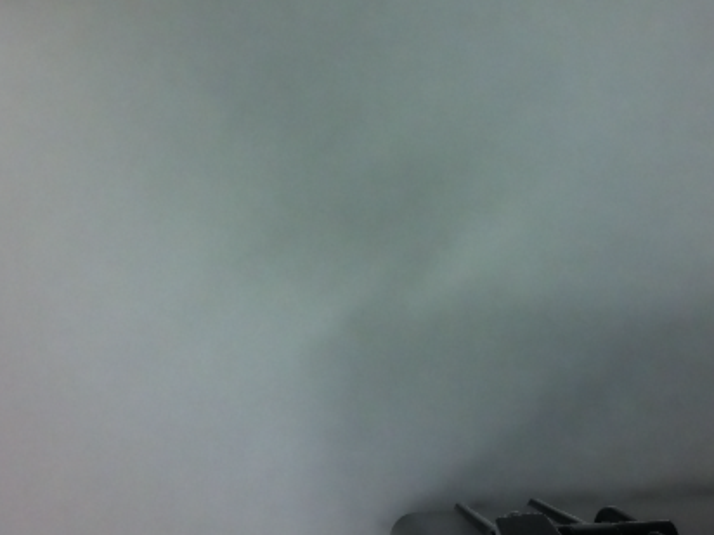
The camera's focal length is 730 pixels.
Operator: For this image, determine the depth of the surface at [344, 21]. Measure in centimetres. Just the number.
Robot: 30.2
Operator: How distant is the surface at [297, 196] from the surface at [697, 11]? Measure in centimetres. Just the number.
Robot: 19.5
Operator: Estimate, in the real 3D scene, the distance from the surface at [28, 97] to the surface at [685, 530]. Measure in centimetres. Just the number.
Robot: 28.6
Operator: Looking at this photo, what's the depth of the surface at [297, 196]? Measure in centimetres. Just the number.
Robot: 29.5
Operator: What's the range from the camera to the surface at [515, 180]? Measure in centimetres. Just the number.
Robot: 30.5
